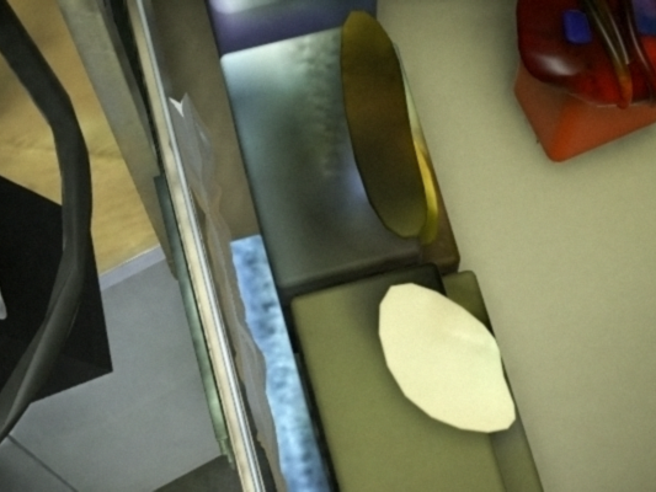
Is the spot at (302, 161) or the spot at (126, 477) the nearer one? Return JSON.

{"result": "spot at (302, 161)"}

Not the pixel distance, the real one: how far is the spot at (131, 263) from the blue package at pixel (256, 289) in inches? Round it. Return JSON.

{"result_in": 14}

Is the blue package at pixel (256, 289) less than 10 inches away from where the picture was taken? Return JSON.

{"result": false}

